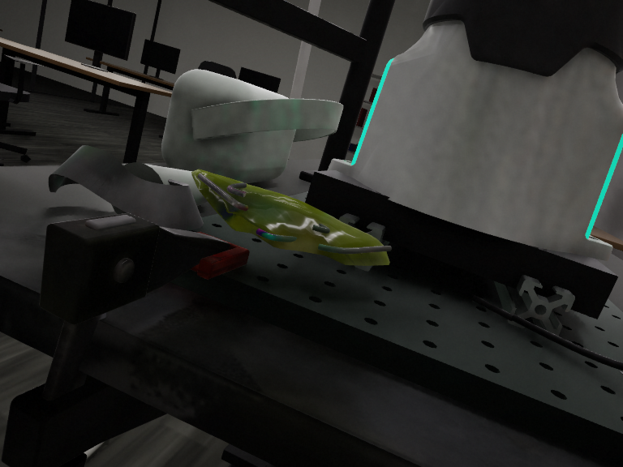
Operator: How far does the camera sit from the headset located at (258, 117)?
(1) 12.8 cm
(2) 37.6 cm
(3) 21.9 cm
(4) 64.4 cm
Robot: (2)
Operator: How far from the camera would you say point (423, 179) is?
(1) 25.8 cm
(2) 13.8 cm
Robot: (1)
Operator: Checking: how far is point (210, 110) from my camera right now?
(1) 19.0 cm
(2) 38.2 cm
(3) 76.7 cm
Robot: (2)
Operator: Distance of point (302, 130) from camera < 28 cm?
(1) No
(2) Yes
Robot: (1)
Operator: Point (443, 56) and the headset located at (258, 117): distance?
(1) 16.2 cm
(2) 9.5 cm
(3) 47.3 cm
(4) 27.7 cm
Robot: (1)
